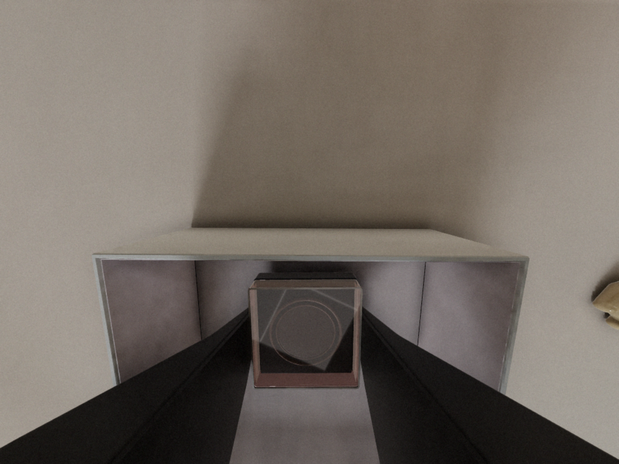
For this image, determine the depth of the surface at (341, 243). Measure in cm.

The camera is 6.9 cm from the surface at (341, 243).

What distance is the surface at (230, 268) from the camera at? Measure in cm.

Approximately 10.4 cm.

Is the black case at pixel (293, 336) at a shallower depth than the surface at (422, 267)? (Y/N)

Y

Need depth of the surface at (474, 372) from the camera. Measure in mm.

That's 72 mm.

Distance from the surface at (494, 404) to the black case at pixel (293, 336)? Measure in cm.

Estimated: 5.9 cm.

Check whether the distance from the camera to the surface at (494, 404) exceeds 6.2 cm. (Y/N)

N

